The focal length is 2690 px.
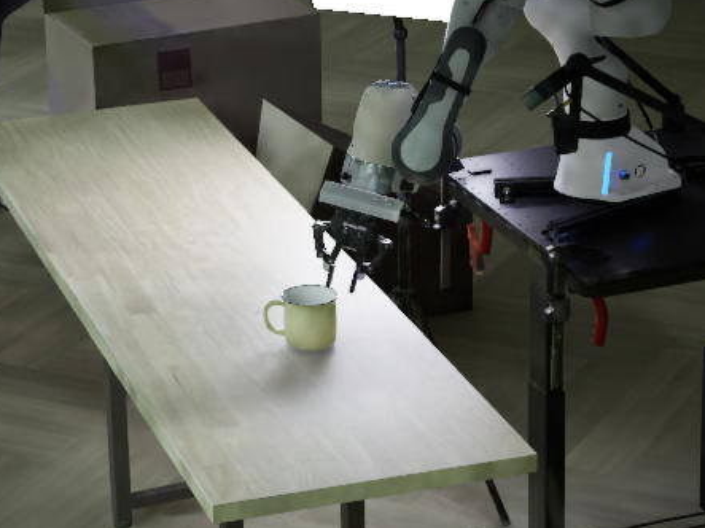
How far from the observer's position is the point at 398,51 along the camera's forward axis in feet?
17.262

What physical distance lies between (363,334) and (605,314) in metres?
0.415

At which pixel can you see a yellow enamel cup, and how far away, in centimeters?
(314, 330), 444.4 centimeters

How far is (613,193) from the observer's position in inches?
184.68

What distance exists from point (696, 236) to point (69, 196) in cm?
128.0

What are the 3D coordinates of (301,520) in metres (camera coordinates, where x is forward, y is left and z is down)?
(5.430, 0.103, 0.519)

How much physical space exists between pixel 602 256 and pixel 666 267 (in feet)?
0.357

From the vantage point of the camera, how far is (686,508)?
5.460 metres

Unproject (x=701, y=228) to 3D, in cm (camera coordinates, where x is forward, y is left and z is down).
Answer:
(466.6, -60.5, -6.2)

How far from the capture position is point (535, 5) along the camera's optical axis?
4623mm

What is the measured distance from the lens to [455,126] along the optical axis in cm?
436.7

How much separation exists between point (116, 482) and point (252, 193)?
0.655 m

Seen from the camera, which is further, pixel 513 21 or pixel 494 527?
pixel 494 527

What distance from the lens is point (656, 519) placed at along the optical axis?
5.415 m

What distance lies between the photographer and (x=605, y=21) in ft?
15.057

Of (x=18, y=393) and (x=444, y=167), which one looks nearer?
(x=444, y=167)

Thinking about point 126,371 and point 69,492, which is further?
point 69,492

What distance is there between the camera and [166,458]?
571.5 centimetres
